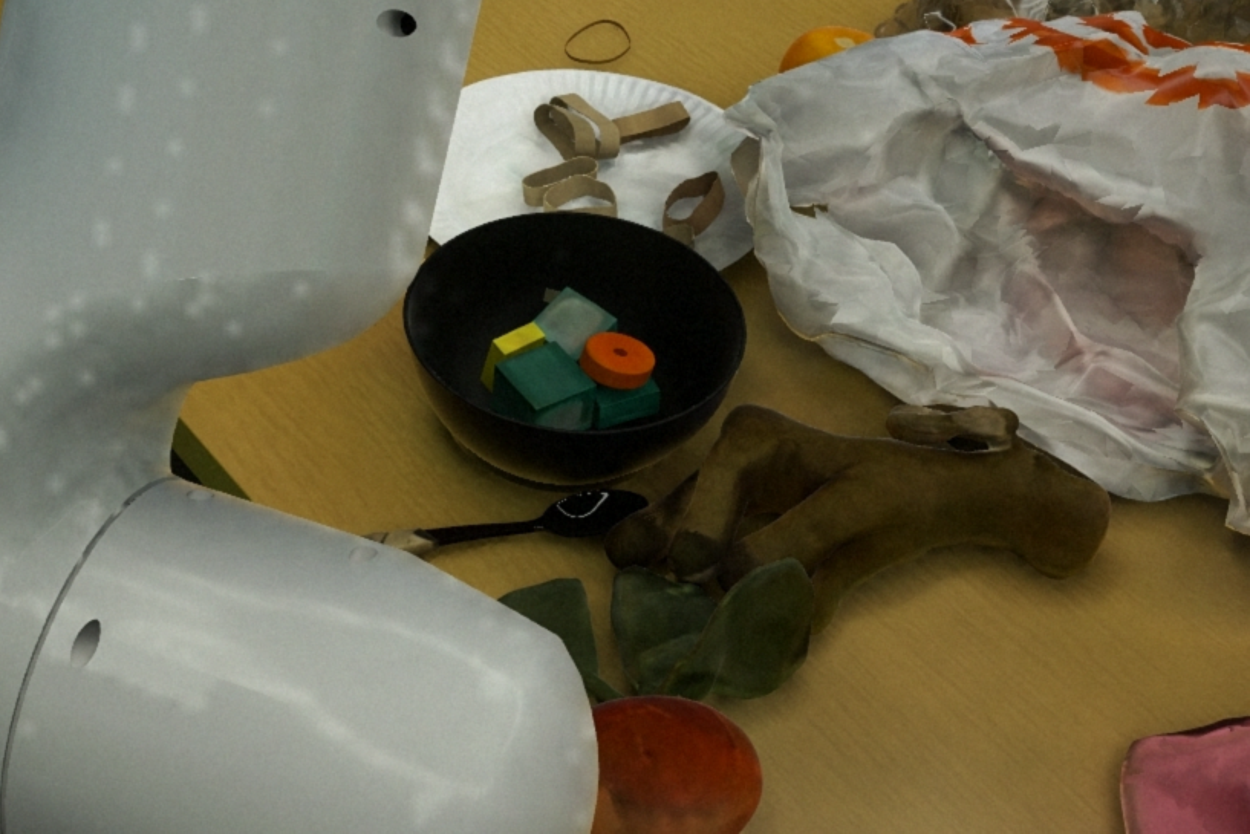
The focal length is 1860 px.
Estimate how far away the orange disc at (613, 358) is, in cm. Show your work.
Real span: about 3.6 cm
Endpoints: (584, 344), (648, 376)
Span in pixels = sqrt((648 - 584)^2 + (376 - 344)^2) = 72 px
Distance from the camera = focal length * real span / span in pixels = 1860 * 3.6 / 72 = 93.0 cm
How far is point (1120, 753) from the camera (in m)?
0.816
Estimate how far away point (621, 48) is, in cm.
124.7
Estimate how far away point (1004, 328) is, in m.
1.031
